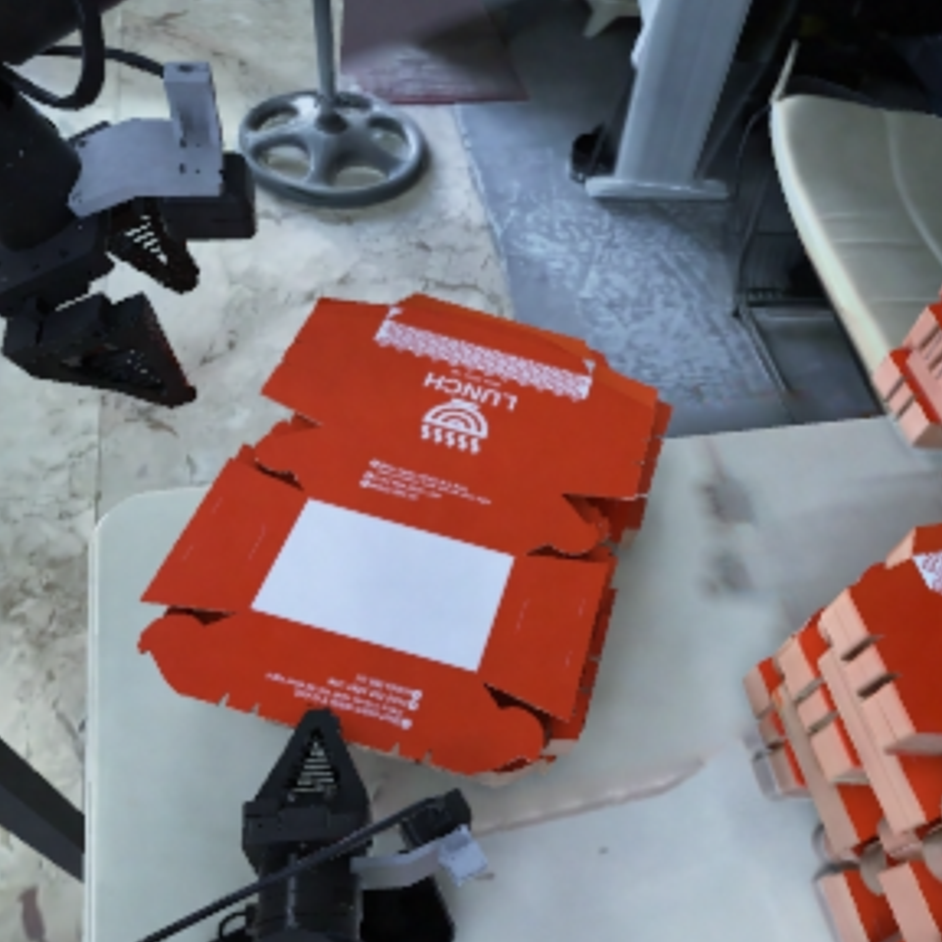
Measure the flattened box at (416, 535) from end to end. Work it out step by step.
True size ≈ 30.2 cm
Edges: (216, 478), (601, 588)
Size in pixels = √((601 − 216)² + (588 − 478)²) = 400 px
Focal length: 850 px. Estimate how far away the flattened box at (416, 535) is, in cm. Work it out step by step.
Depth = focal length × true size / size in pixels = 850 × 30.2 / 400 = 64.2 cm
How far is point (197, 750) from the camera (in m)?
0.661
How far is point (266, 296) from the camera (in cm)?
193.4
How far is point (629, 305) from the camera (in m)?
2.108
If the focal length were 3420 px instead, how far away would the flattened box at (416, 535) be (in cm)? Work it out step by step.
Depth = focal length × true size / size in pixels = 3420 × 30.2 / 400 = 258.2 cm
